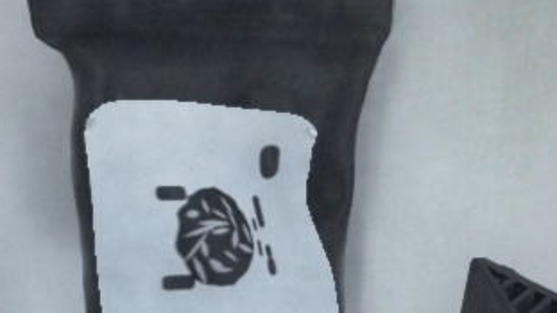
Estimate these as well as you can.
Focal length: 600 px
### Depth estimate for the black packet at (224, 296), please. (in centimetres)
12.7 centimeters

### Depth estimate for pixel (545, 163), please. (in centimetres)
17.2 centimeters

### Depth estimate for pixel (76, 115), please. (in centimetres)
12.9 centimeters

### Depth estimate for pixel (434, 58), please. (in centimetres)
16.9 centimeters

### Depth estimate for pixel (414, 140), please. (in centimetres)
17.0 centimeters

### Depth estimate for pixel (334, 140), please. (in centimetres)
14.2 centimeters

